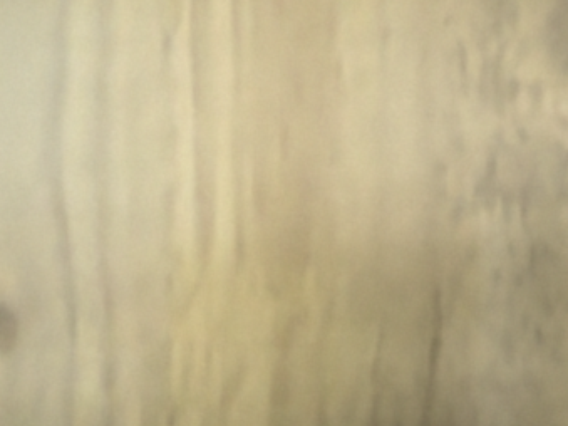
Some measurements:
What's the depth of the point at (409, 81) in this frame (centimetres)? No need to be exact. 15
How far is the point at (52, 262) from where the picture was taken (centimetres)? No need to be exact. 14
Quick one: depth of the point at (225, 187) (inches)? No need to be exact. 6
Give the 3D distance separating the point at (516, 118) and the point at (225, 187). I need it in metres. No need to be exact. 0.06
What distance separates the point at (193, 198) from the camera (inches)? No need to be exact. 6
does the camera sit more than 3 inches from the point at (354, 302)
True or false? true
